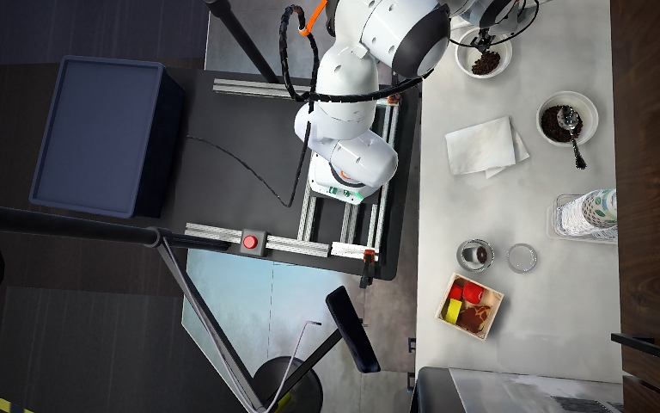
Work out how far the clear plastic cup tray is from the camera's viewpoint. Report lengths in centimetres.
It's about 116 centimetres away.
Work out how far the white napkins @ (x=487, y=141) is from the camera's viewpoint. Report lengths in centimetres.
It's about 125 centimetres away.
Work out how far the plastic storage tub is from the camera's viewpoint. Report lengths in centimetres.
It's about 135 centimetres away.
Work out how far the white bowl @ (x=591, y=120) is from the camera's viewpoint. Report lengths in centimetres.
It's about 118 centimetres away.
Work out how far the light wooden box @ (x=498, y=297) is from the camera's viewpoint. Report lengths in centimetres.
It's about 114 centimetres away.
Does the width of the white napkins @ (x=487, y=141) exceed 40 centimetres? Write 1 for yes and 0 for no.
0
